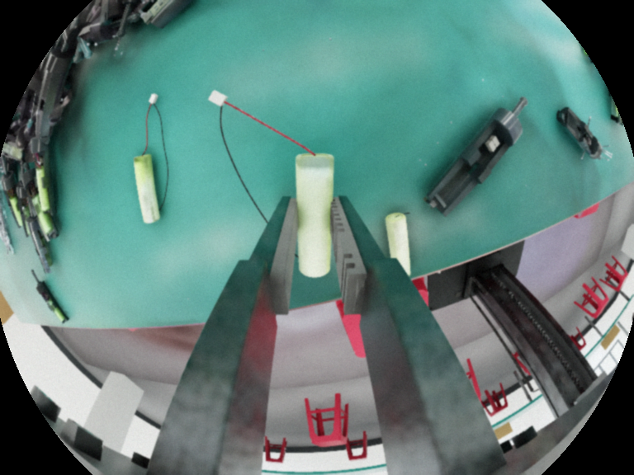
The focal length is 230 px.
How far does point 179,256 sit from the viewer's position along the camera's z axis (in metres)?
0.168

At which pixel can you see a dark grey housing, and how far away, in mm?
(484, 148), 123 mm

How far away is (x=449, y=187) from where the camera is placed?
0.140m

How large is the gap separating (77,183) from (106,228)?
0.062m

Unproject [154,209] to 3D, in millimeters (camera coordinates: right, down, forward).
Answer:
(-123, -22, 139)

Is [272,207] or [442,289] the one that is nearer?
[272,207]

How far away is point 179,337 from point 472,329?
7.401 feet

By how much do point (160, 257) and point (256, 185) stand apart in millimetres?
116

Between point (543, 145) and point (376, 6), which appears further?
point (543, 145)

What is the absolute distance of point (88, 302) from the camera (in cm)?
20.4

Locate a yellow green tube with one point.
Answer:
(316, 172)

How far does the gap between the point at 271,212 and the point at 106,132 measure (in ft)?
0.546

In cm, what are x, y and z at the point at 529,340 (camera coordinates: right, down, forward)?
(57.9, 28.0, 37.1)

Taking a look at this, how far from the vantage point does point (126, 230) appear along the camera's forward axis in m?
0.156

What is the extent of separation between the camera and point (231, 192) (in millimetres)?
146

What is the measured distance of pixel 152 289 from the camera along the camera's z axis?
0.186 m

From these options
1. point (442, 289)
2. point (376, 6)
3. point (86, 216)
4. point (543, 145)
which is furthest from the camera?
point (442, 289)

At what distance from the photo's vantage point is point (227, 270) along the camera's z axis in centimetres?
17.5

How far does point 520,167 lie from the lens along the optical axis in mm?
136
